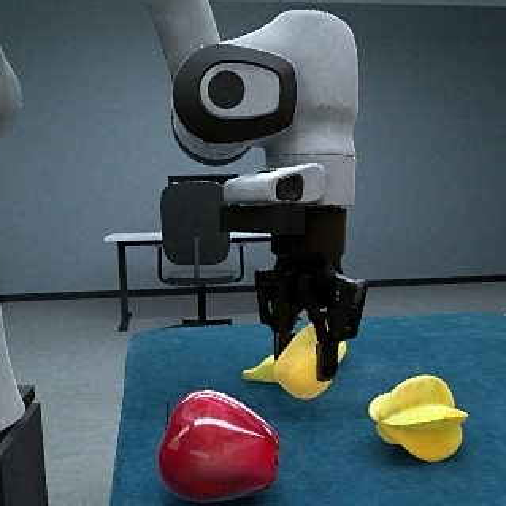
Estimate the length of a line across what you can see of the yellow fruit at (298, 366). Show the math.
Actual span ≈ 5.9 cm
Edge pixels: (291, 341), (308, 397)
Span in pixels = √((308 − 291)² + (397 − 341)²) = 59 px
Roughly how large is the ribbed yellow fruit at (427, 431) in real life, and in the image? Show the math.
Actual span ≈ 7.5 cm
Edge pixels: (396, 387), (446, 458)
Span in pixels = √((446 − 396)² + (458 − 387)²) = 87 px
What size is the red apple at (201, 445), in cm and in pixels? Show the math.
Actual span ≈ 8.1 cm
Edge pixels: (161, 441), (277, 455)
Span in pixels = √((277 − 161)² + (455 − 441)²) = 117 px
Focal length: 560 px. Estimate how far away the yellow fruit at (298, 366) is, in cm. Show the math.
Distance from the camera = focal length × actual span / span in pixels = 560 × 5.9 / 59 = 56.0 cm
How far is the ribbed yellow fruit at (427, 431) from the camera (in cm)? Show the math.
Distance from the camera = focal length × actual span / span in pixels = 560 × 7.5 / 87 = 48.3 cm
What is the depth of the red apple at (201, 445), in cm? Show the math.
Distance from the camera = focal length × actual span / span in pixels = 560 × 8.1 / 117 = 38.8 cm
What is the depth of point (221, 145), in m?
0.507
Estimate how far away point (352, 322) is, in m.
0.532
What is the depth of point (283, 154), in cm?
51.6
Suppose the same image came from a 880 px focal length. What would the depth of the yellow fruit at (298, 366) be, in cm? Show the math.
Distance from the camera = focal length × actual span / span in pixels = 880 × 5.9 / 59 = 88.0 cm
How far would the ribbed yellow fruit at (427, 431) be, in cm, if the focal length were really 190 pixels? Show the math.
Distance from the camera = focal length × actual span / span in pixels = 190 × 7.5 / 87 = 16.4 cm
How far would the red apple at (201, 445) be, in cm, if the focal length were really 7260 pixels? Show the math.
Distance from the camera = focal length × actual span / span in pixels = 7260 × 8.1 / 117 = 502.6 cm
